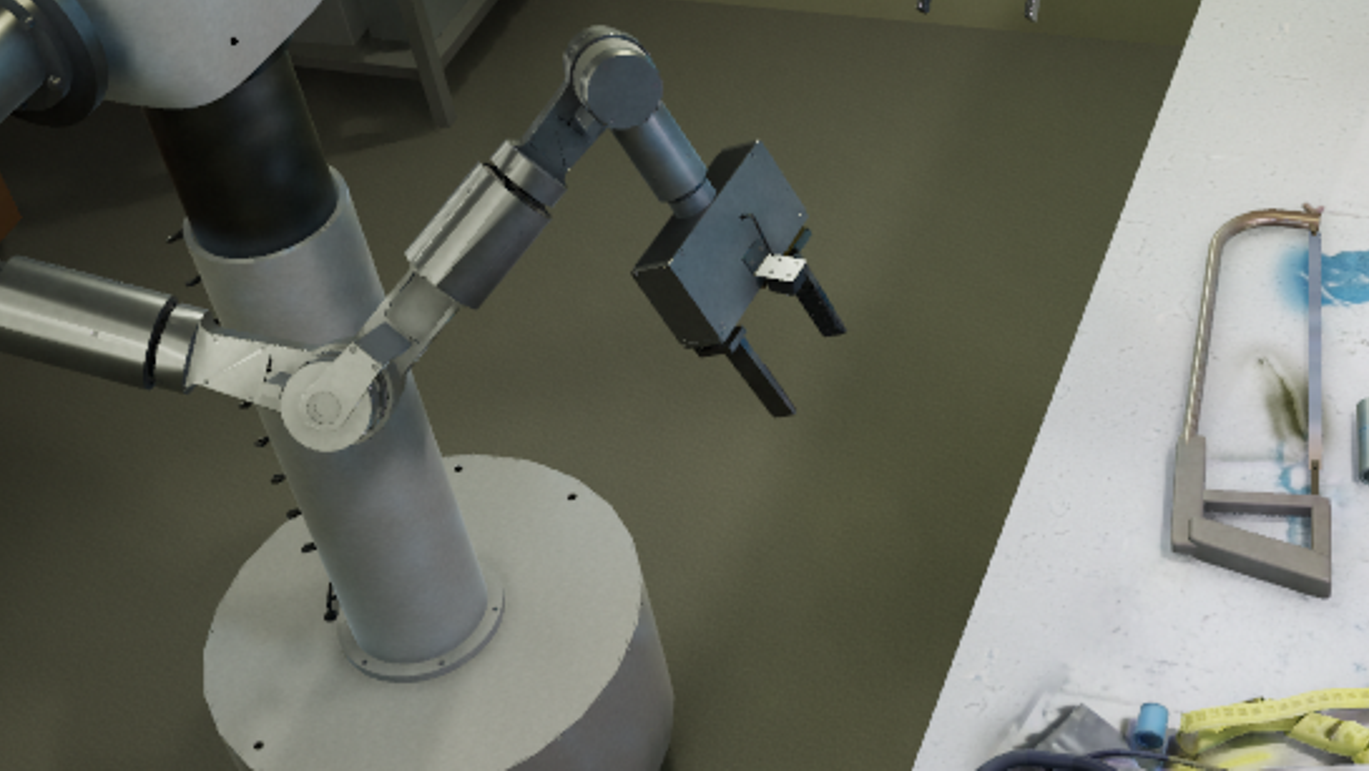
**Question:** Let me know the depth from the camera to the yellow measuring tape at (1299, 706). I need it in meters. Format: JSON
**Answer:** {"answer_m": 1.48}

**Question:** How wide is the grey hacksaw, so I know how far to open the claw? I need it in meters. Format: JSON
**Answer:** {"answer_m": 0.11}

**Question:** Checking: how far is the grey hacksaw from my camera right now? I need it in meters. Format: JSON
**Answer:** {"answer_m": 1.59}

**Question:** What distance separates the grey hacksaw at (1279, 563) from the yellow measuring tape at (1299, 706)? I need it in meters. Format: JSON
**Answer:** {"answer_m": 0.14}

